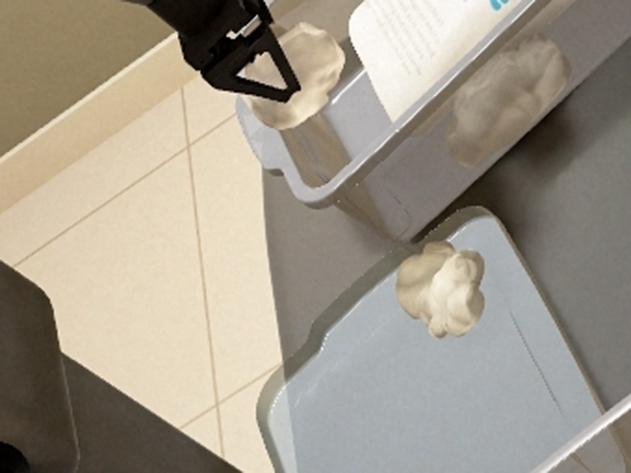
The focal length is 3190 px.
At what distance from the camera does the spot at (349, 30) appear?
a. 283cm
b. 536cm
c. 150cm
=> a.
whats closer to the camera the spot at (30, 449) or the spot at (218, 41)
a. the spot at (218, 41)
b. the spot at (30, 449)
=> b.
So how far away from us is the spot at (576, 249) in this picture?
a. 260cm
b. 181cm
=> a.
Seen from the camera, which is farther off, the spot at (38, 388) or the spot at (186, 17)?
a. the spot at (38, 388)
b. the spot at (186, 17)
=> b.
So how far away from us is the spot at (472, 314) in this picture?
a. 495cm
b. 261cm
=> b.
